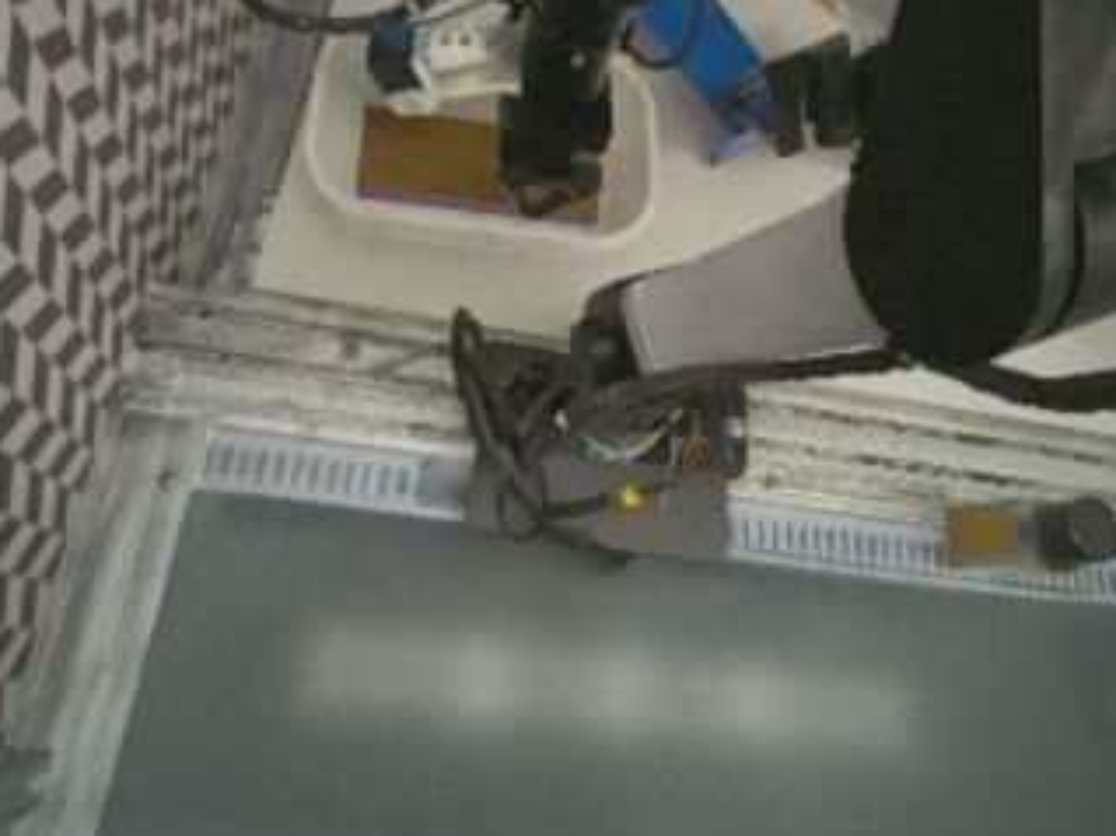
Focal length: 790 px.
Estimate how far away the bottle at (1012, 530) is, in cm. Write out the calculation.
Real span ≈ 5.4 cm
Endpoints: (1010, 497), (1016, 576)
Span in the image = sqrt((1016 - 1010)^2 + (576 - 497)^2) = 79 px
Distance from the camera = focal length * real span / span in the image = 790 * 5.4 / 79 = 54.0 cm
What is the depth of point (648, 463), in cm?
54.3
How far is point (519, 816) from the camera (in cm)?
47.3
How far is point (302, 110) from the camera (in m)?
0.63
